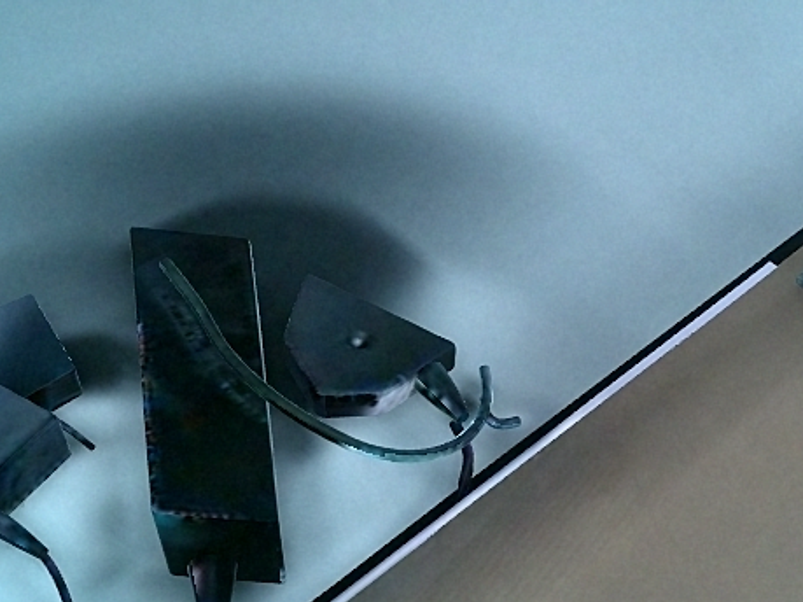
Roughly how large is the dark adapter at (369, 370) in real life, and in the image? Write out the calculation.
Actual span: about 7.9 cm
Endpoints: (285, 330), (416, 393)
Span in pixels = sqrt((416 - 285)^2 + (393 - 330)^2) = 145 px
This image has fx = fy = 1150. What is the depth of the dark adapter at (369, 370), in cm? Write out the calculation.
Depth = focal length * actual span / span in pixels = 1150 * 7.9 / 145 = 62.7 cm
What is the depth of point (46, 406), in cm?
59.3
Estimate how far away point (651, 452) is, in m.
0.629
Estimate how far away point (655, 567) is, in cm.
58.8
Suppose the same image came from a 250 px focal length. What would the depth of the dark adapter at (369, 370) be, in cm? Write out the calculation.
Depth = focal length * actual span / span in pixels = 250 * 7.9 / 145 = 13.6 cm
